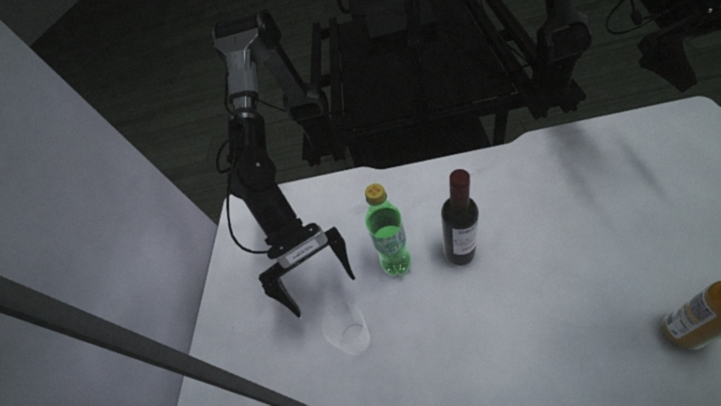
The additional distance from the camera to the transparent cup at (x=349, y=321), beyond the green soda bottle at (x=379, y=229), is 8.4 cm.
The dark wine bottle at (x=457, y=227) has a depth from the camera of 56.1 cm.
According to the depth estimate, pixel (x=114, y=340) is 10.0 cm from the camera.
